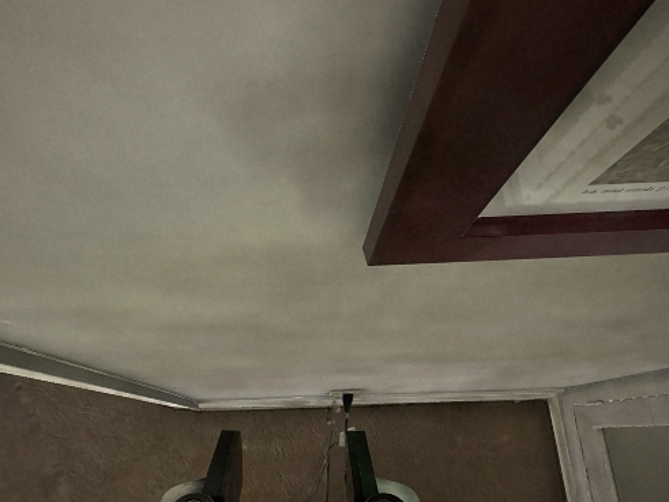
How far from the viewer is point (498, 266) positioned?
324 mm

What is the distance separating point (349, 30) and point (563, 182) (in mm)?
108

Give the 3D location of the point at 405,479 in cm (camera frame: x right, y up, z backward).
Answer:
(19.1, -62.7, -138.7)

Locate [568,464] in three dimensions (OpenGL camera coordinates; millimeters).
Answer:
(638, -584, -1409)

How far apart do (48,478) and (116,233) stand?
143.9 cm

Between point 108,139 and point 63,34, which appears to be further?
point 108,139

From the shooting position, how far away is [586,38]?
0.349 feet

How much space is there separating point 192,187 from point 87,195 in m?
0.044

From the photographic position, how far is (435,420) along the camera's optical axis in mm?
1445

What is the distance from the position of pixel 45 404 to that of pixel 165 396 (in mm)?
595

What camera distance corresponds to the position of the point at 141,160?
175mm

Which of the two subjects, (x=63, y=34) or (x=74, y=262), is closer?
(x=63, y=34)

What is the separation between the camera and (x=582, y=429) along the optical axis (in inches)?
53.19

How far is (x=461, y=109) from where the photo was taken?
12.7 cm

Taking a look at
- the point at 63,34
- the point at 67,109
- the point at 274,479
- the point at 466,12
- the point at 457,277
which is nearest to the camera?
the point at 466,12

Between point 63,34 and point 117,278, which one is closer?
point 63,34

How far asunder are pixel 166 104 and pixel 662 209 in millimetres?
209

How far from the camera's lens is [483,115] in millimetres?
130

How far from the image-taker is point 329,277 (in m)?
0.325

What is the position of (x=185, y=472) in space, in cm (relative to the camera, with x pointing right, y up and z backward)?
(-41.4, -61.3, -135.7)

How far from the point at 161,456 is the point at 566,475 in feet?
3.667

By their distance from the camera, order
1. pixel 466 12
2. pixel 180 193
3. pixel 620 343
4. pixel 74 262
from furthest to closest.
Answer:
pixel 620 343
pixel 74 262
pixel 180 193
pixel 466 12

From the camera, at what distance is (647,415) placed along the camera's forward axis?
1096 mm
